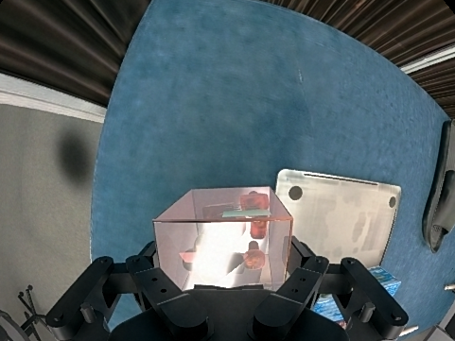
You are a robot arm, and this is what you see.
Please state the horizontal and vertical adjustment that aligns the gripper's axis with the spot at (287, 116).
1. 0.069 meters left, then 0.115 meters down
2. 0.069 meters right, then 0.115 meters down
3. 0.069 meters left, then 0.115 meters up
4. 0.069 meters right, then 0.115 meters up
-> 4.
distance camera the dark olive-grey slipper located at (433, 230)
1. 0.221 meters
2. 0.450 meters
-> 1.
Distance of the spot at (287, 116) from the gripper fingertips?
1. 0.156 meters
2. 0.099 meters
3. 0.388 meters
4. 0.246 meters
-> 1.
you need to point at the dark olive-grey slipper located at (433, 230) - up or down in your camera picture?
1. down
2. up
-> 1.
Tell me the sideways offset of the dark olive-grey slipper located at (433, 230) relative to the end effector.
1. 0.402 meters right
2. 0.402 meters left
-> 1.
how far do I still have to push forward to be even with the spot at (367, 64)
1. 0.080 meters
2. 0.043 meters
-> 1.
